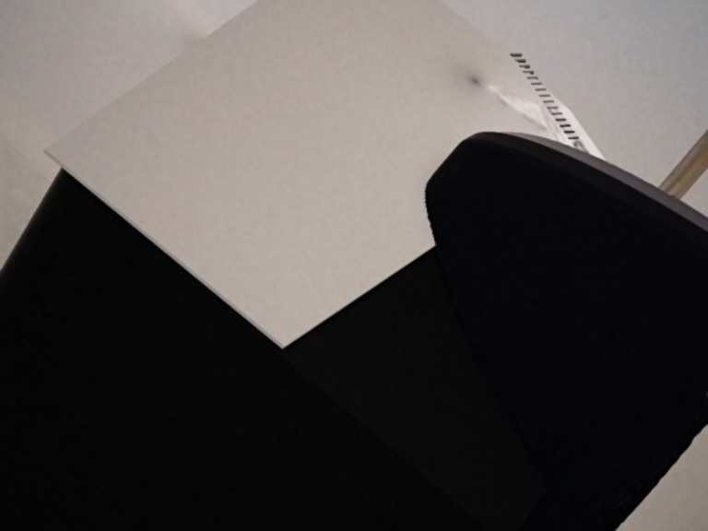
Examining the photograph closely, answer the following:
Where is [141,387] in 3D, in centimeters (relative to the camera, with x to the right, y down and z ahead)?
(-15.0, 8.6, 148.9)

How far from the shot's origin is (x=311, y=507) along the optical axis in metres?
1.467

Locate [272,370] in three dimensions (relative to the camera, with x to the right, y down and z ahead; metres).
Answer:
(-0.055, 0.071, 1.429)

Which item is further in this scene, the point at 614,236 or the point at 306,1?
the point at 306,1

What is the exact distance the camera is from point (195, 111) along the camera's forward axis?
1.547 metres

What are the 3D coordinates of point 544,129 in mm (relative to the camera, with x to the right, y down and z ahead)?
(160, -114, 1768)

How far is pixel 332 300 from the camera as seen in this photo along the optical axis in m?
1.480

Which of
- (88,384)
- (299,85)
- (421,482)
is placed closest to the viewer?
(421,482)

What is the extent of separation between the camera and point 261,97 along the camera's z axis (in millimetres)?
1599

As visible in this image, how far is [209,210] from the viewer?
58.20 inches

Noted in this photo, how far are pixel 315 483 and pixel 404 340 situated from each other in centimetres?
12.2

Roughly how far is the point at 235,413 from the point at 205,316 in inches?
2.95

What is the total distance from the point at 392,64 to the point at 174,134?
10.50 inches

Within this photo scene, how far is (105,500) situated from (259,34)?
0.384 metres

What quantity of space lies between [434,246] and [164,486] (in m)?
0.272

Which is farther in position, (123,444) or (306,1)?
(306,1)

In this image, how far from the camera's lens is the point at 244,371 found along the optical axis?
1.441 meters

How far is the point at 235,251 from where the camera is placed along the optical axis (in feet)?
4.800

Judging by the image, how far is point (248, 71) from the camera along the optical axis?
5.291 ft

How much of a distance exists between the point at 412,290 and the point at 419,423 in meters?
0.130

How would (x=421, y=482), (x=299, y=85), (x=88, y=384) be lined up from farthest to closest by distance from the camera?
(x=299, y=85) → (x=88, y=384) → (x=421, y=482)

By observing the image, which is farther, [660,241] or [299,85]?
[299,85]

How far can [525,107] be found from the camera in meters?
1.776
